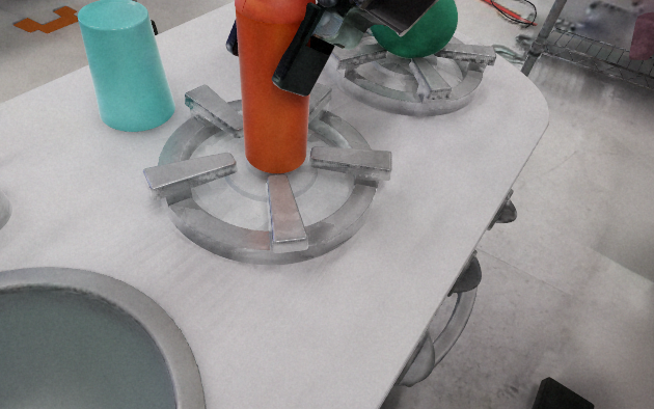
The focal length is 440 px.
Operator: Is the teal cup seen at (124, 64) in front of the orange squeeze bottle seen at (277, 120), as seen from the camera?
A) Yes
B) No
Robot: B
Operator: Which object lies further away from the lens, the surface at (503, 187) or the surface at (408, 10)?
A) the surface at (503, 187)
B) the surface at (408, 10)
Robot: A
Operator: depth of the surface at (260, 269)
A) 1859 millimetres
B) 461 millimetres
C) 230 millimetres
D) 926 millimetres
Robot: C
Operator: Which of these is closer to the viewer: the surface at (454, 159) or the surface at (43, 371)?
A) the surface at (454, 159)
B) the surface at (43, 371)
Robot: B
